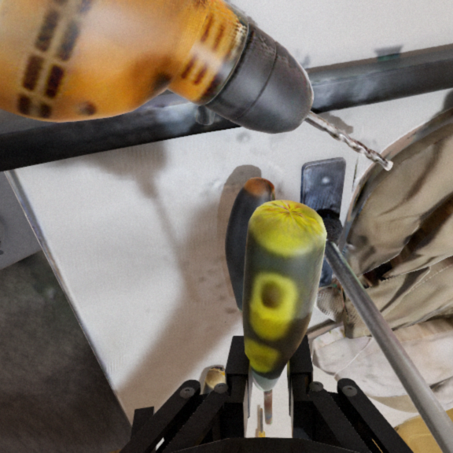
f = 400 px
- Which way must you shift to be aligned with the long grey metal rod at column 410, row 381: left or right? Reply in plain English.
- The side of the gripper that the long grey metal rod at column 410, row 381 is on is the right.
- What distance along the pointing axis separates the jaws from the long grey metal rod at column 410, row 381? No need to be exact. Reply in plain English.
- The forward distance from the fingertips along the gripper's axis to the long grey metal rod at column 410, row 381 is 5 cm.
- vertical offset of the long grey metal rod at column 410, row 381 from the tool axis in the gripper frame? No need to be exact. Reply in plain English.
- The TCP, moving up or down in the tool frame to center on the long grey metal rod at column 410, row 381, needs to go 5 cm down.
